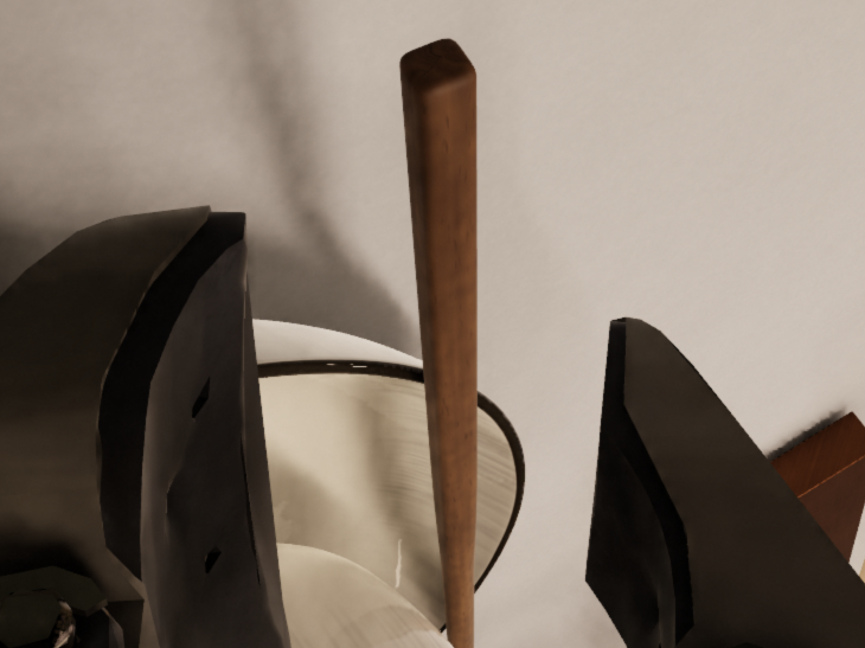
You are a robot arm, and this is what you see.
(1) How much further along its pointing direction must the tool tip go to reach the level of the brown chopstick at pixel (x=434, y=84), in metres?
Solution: About 0.018 m
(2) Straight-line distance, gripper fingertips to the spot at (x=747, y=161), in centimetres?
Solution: About 14.7 cm
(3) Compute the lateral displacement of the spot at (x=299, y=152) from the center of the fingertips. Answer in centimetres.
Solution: Left: 2.3 cm
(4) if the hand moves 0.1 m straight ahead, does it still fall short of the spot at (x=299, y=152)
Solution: No
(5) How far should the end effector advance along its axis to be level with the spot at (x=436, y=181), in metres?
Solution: About 0.021 m
